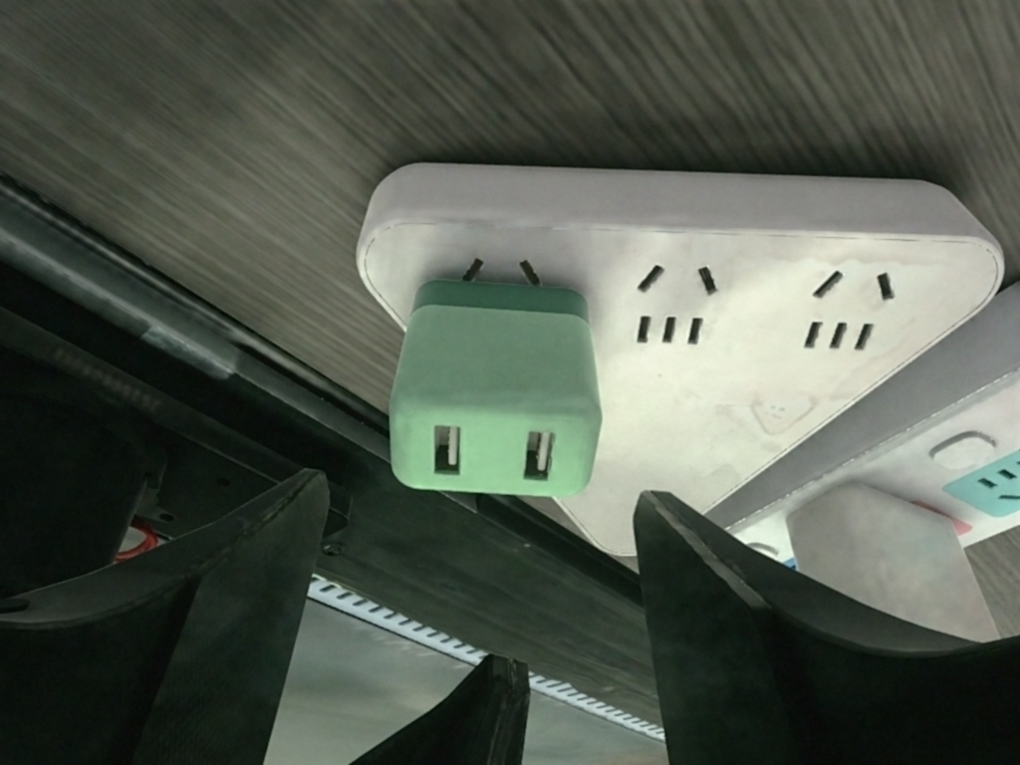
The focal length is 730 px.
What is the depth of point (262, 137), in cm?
18.2
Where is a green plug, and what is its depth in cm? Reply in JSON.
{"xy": [511, 390], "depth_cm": 13.8}
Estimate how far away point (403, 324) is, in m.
0.18
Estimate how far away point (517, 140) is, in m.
0.18
